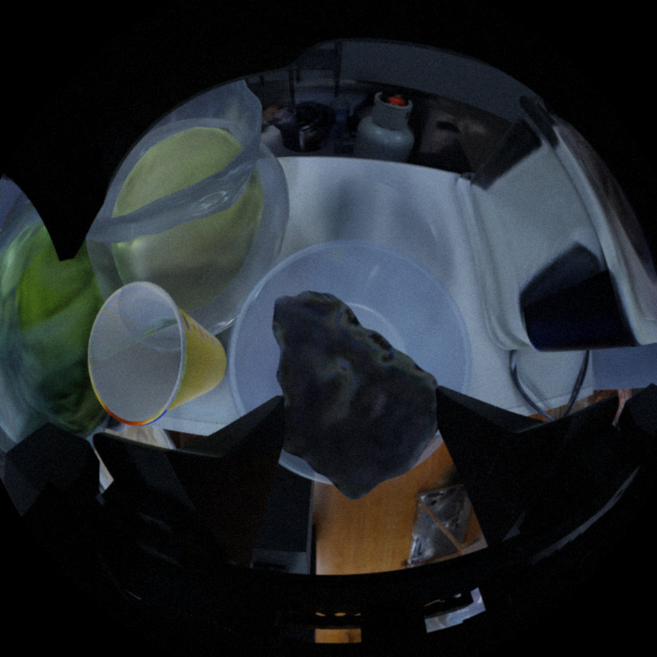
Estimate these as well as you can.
Compute the depth of the surface at <268, 437> in camera coordinates. Round it. Tell me briefly. Answer: Close to 0.08 meters.
Not the pixel distance, the real one: how far is the surface at <238, 443> from the surface at <185, 405>? Round it. Tell me briefly. Answer: About 0.19 meters, straight-line.
Please verify whether the lens is less than 0.04 meters from the surface at <238, 443>. Write 1 for yes and 0 for no. Answer: 0
How far back from the lens is the surface at <185, 405>? Round it. Tell me briefly. Answer: Somewhere near 0.21 meters.
The surface at <380, 373> closer than the surface at <466, 215>? Write 1 for yes and 0 for no. Answer: 1
What's the camera depth reading for the surface at <565, 370>? Round it. Tell me briefly. Answer: I'd say 0.23 meters.
Give me the range from the camera to the surface at <85, 382>. Round it. Tell me briefly. Answer: Around 0.12 meters.
How long would a straight line from the surface at <268, 437> to the surface at <466, 215> be? Round it. Tell me briefly. Answer: It's about 0.31 meters.
